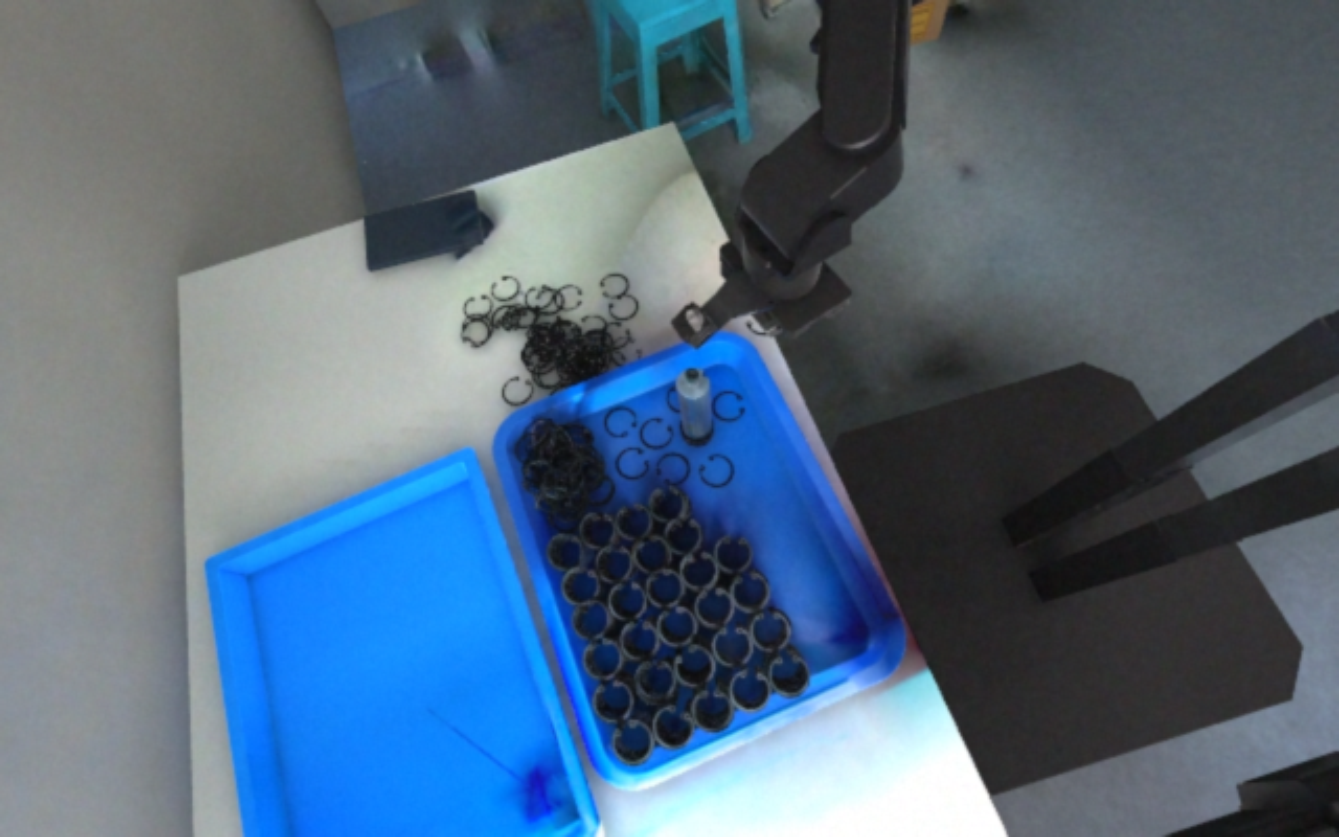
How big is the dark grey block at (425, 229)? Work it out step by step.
Actual size ~ 14.8 cm
Edges: (366, 244), (478, 216)
Apparent size = sqrt((478 - 366)**2 + (244 - 216)**2) = 115 px
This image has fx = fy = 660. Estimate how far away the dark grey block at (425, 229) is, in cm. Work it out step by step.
Depth = focal length * actual size / apparent size = 660 * 14.8 / 115 = 84.9 cm
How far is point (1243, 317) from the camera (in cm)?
151.6
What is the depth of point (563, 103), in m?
1.95
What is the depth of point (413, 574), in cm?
68.1
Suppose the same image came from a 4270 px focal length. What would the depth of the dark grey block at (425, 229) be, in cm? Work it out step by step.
Depth = focal length * actual size / apparent size = 4270 * 14.8 / 115 = 549.5 cm
